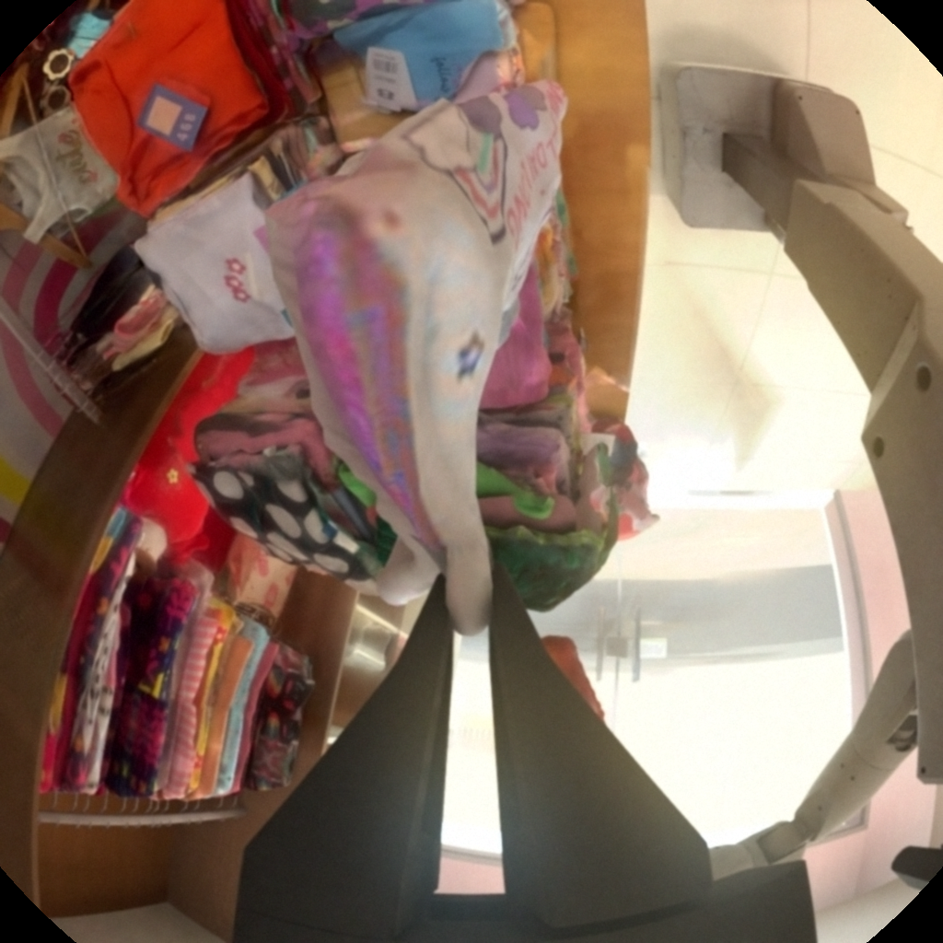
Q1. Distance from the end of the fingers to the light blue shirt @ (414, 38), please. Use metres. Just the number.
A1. 0.431

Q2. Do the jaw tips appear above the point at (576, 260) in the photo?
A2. no

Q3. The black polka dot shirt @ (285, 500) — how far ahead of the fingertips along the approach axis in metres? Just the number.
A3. 0.200

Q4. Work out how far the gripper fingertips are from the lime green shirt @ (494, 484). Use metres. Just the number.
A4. 0.227

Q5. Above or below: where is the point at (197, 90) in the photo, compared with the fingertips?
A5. above

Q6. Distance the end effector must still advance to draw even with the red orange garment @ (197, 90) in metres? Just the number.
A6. 0.304

